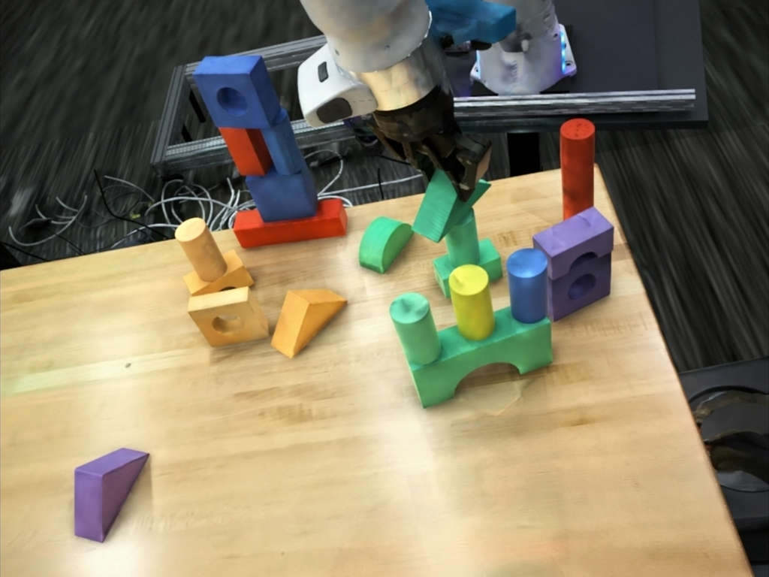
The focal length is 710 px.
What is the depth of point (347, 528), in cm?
70.2
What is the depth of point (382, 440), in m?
0.757
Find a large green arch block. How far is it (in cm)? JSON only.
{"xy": [524, 337], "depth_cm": 72.6}
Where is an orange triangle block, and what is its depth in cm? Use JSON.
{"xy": [309, 318], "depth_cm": 84.4}
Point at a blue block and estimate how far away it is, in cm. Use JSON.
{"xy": [251, 80], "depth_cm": 78.2}
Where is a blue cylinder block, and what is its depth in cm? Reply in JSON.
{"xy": [532, 300], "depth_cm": 69.2}
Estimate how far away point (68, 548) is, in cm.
74.8
